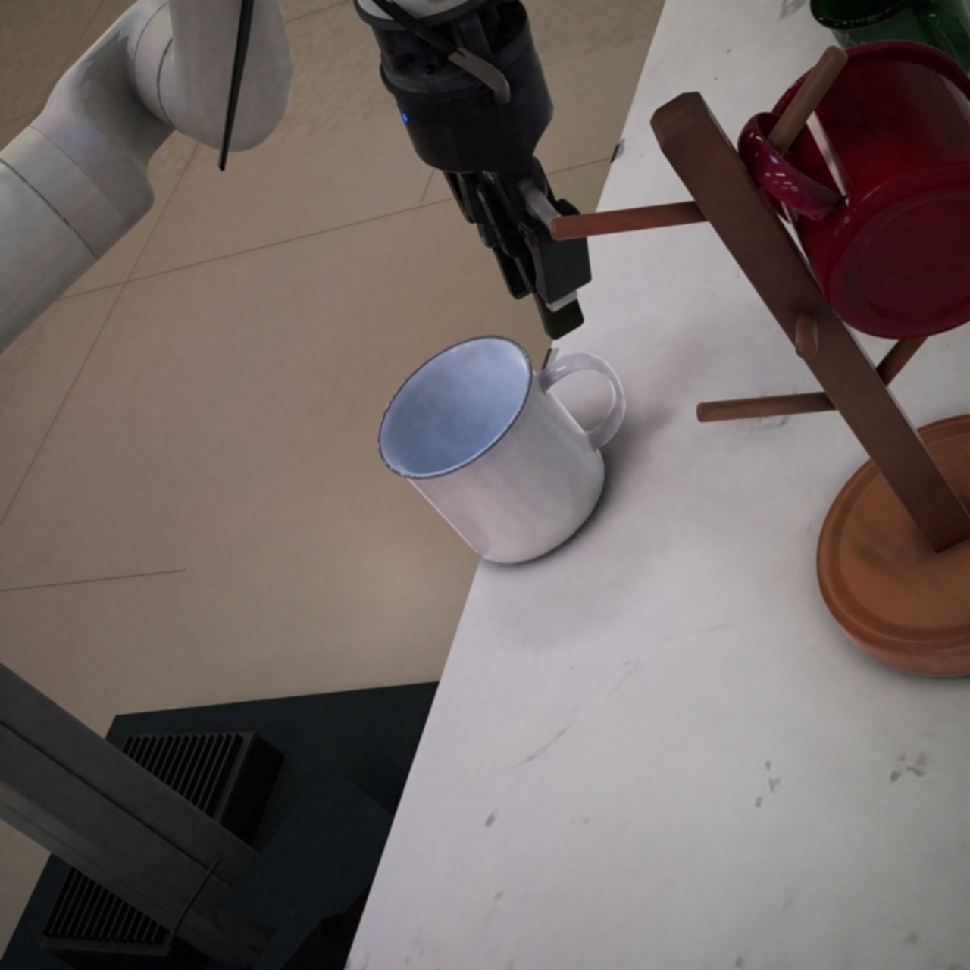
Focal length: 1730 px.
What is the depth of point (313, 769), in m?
1.724
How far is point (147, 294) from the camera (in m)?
2.716
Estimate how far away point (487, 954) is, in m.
0.890
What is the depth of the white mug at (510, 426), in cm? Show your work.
Physical size: about 13.6 cm
Opposite edges: (434, 354), (594, 507)
Size in pixels = sqrt((594 - 434)^2 + (507 - 354)^2) = 221 px
Distance = focal length * physical size / size in pixels = 1730 * 13.6 / 221 = 106.5 cm
